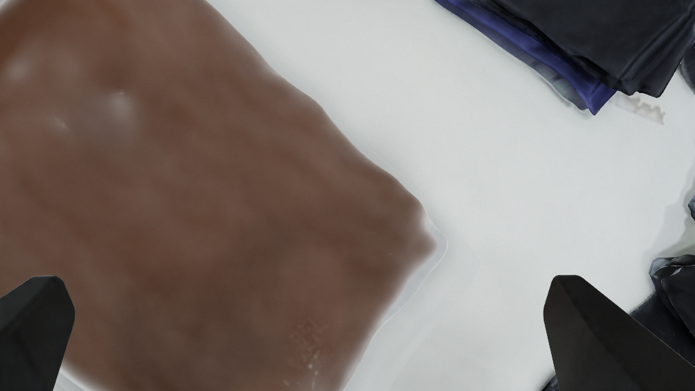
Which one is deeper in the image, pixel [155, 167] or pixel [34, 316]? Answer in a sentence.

As for pixel [34, 316] and pixel [155, 167], the farther away is pixel [155, 167].

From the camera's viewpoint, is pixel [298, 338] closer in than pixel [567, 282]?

No

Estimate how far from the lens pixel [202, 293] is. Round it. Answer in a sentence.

In this image, the depth of pixel [202, 293] is roughly 25 cm.

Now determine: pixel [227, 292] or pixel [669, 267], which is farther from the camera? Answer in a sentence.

As for pixel [227, 292] and pixel [669, 267], the farther away is pixel [669, 267].

